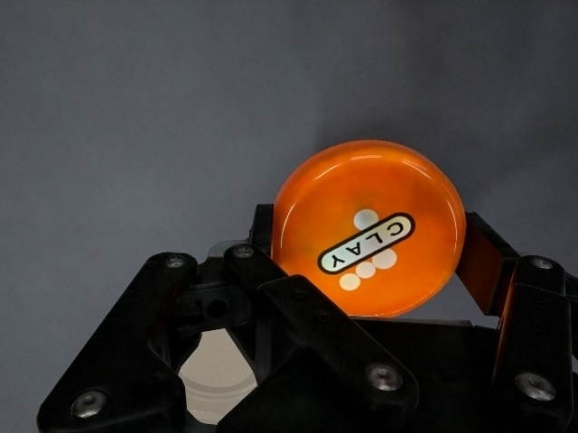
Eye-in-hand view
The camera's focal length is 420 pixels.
Q: Depth of the spot at pixel (421, 209) from the viewer? No need to be exact.
A: 0.15 m.
Q: Work out whether the spot at pixel (159, 22) or the spot at pixel (62, 204) is the more distant one.
A: The spot at pixel (62, 204).
Q: Checking: how far is the spot at pixel (68, 278) from my camera right now? No need to be exact.
A: 0.22 m.
